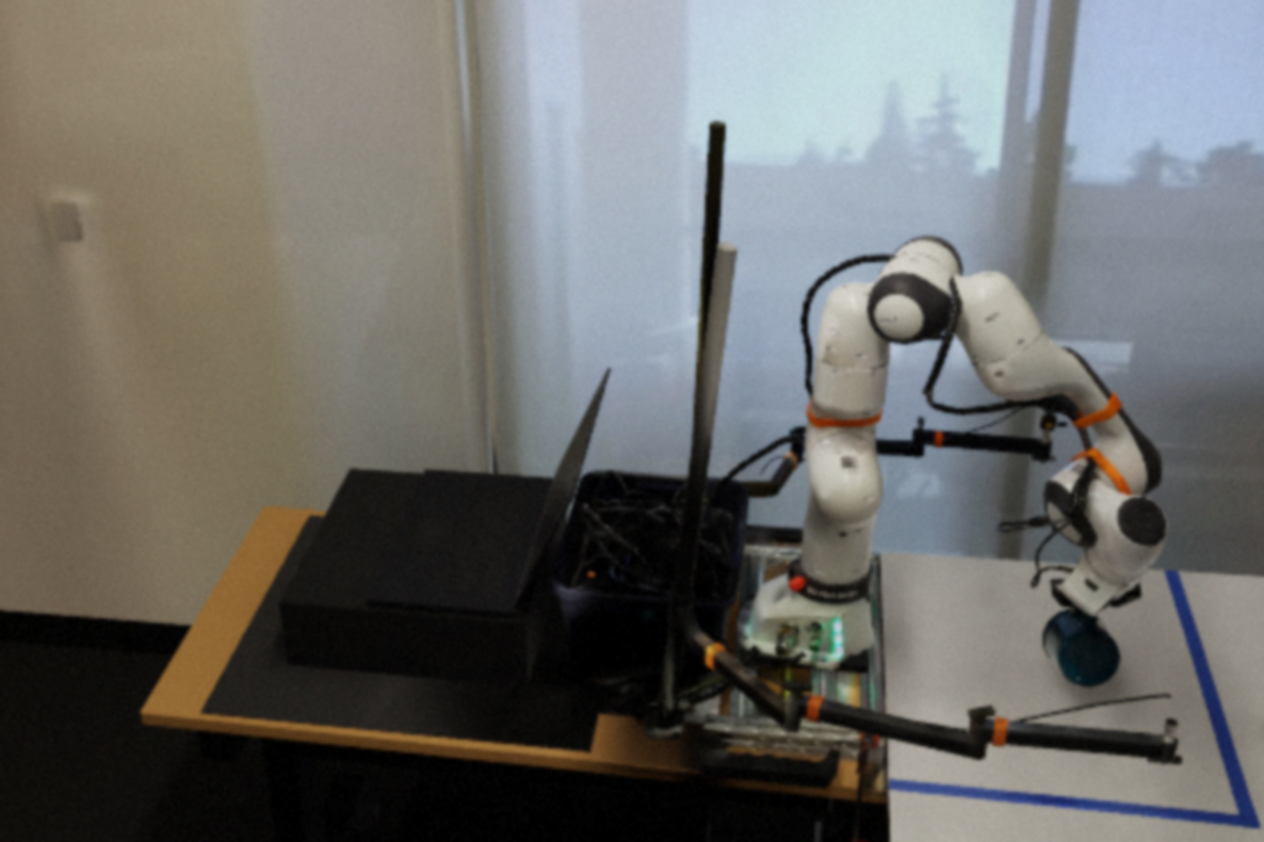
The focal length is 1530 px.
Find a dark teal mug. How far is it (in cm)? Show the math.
Pixel: (1078, 653)
Edges: (1055, 613), (1107, 682)
Size in pixels = sqrt((1107 - 1055)**2 + (682 - 613)**2) = 86 px
Actual size ~ 13.2 cm
Depth = focal length * actual size / size in pixels = 1530 * 13.2 / 86 = 234.8 cm
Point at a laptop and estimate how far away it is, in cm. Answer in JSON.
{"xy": [466, 562], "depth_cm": 257.6}
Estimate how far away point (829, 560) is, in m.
2.419
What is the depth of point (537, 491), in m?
2.766
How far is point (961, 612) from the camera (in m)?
2.661
